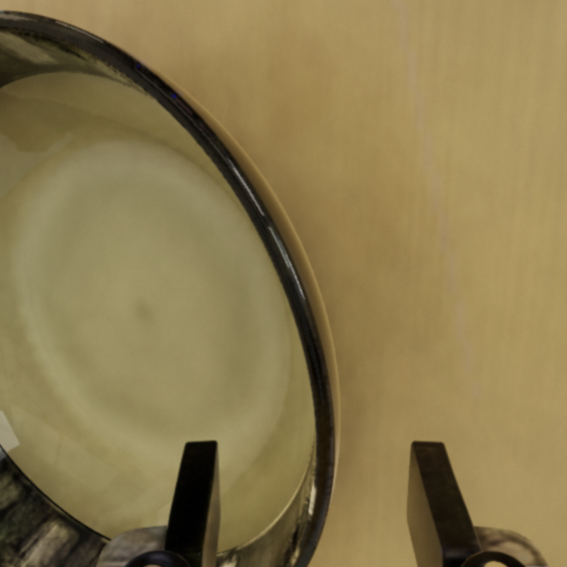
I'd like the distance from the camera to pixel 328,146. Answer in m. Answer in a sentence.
The range from the camera to pixel 328,146 is 0.23 m.
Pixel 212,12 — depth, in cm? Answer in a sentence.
Pixel 212,12 is at a depth of 23 cm.
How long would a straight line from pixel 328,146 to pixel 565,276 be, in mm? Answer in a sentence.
Pixel 565,276 lies at a distance from pixel 328,146 of about 77 mm.
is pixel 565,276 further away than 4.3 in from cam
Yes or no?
yes
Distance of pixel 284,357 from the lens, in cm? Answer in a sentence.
The distance between the lens and pixel 284,357 is 24 cm.
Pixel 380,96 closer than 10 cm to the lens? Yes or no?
no
